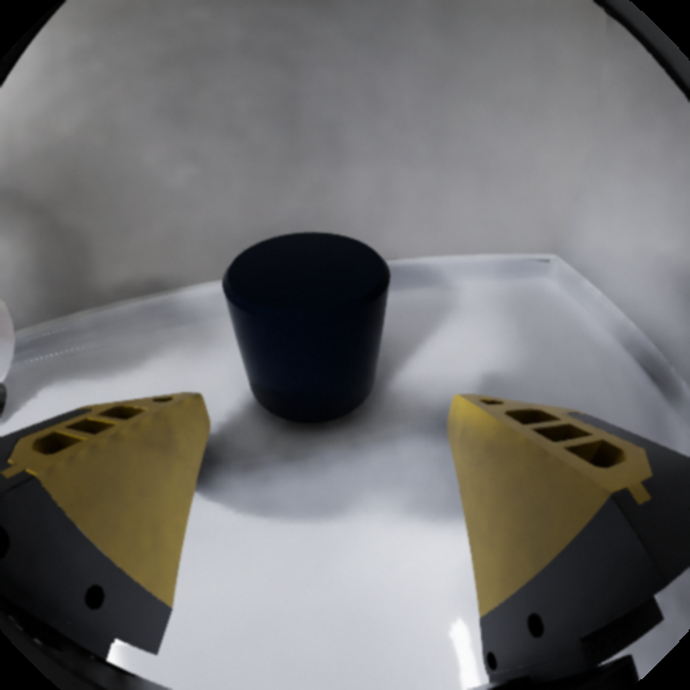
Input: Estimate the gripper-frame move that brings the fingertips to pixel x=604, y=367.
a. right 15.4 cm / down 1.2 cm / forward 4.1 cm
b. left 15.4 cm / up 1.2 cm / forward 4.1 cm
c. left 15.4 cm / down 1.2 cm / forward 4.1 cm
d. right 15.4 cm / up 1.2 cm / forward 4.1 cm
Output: a. right 15.4 cm / down 1.2 cm / forward 4.1 cm
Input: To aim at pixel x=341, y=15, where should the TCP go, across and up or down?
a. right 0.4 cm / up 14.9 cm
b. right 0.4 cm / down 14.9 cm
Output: a. right 0.4 cm / up 14.9 cm
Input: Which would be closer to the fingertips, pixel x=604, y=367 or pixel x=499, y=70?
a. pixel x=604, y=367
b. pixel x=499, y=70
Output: a. pixel x=604, y=367
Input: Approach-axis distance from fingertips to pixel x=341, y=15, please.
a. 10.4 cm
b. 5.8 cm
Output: b. 5.8 cm
